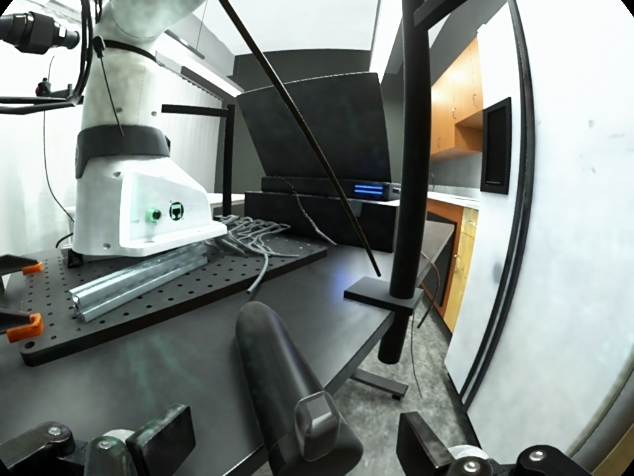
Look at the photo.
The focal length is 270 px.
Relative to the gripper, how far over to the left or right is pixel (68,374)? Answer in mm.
left: 172 millimeters

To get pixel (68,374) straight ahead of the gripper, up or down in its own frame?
down

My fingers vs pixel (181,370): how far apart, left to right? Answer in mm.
left: 87 millimeters

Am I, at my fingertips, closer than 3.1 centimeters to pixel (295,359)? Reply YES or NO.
NO

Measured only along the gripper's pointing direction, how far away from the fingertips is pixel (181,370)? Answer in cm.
6.5 centimeters

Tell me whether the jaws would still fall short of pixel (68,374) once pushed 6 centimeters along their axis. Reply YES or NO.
NO

